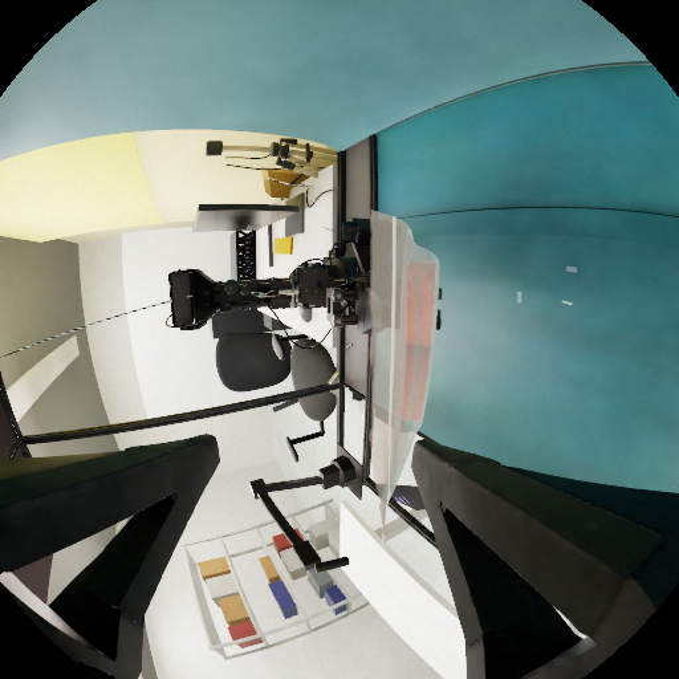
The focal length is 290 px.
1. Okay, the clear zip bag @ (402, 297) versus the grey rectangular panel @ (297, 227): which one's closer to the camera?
the clear zip bag
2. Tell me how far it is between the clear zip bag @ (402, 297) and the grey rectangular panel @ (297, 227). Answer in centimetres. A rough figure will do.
102 cm
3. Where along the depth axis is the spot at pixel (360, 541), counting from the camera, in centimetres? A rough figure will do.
103 cm
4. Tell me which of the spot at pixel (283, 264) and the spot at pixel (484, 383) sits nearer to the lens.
the spot at pixel (484, 383)
